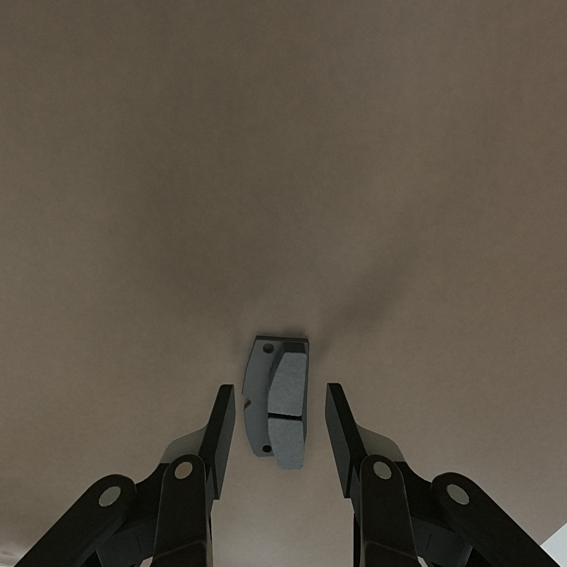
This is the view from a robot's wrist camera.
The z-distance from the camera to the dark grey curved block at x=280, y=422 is 13.9 centimetres.
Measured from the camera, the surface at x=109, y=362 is 14.4 centimetres away.
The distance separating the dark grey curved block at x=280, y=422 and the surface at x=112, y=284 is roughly 12.3 centimetres.
